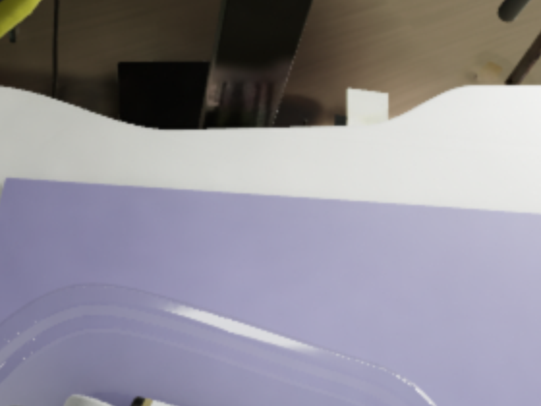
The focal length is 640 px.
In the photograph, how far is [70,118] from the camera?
0.320m

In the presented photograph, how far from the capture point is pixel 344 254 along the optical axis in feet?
1.009

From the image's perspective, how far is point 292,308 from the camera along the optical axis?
0.288 metres

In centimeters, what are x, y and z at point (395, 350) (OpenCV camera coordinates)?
(5.6, 6.5, 28.7)

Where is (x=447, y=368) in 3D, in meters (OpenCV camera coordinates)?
(0.079, 0.073, 0.287)

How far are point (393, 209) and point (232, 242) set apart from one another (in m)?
0.086

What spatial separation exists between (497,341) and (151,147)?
19.0 centimetres

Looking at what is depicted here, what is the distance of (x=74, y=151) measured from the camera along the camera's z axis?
31.1 centimetres

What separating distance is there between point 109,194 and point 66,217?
21 millimetres

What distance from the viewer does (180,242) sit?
0.966ft

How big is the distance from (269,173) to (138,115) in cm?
92.0

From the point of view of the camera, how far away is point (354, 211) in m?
0.322

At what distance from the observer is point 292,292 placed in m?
0.292

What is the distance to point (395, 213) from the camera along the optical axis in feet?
1.069

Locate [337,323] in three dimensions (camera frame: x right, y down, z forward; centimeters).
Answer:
(3.0, 5.3, 28.8)

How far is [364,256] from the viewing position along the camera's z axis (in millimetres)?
309

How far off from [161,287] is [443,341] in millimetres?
128
